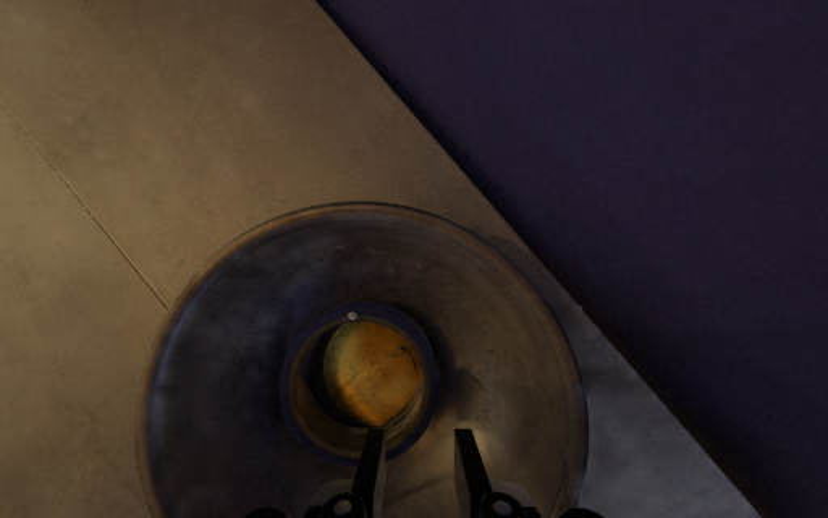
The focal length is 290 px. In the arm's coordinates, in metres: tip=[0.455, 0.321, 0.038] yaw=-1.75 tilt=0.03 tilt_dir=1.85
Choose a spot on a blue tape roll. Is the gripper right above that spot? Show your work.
Blue tape roll: pixel (309, 429)
Spot straight below the gripper: (420, 380)
Gap right in the image: about -0.065 m
Gap up in the image: about -0.019 m
Image right, in the arm's axes = (cos(yaw), sin(yaw)) = (cos(-1.75), sin(-1.75)) = (-0.178, -0.984)
Image up, in the arm's axes = (-sin(yaw), cos(yaw)) = (0.984, -0.178)
Move = gap right * image right + gap up * image up = -0.065 * (-0.178, -0.984) + (-0.019) * (0.984, -0.178) = (-0.007, 0.067) m
New position = tip + move = (0.455, 0.321) + (-0.007, 0.067) = (0.448, 0.388) m
Distance to move = sqrt((-0.007)^2 + 0.067^2) = 0.067 m
Lined up (within 0.02 m)? 0.067 >= 0.02, so no
